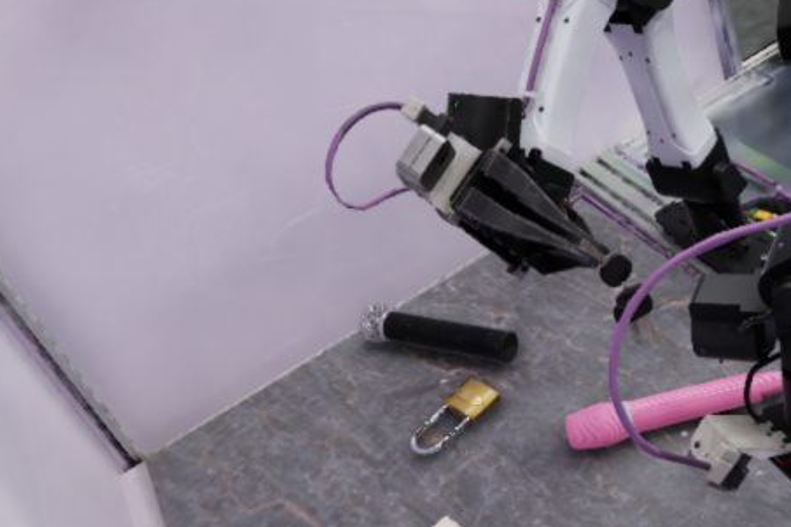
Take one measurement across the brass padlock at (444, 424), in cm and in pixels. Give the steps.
Physical size ≈ 11.4 cm
Endpoints: (415, 451), (486, 386)
Size in pixels = sqrt((486 - 415)^2 + (451 - 386)^2) = 96 px
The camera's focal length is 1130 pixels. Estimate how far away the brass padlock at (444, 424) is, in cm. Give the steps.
Distance from the camera = focal length * physical size / size in pixels = 1130 * 11.4 / 96 = 134.2 cm
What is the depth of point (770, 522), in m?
1.062
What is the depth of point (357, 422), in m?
1.387
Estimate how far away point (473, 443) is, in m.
1.286
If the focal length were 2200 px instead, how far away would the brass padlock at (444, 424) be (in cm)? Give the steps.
Distance from the camera = focal length * physical size / size in pixels = 2200 * 11.4 / 96 = 261.2 cm
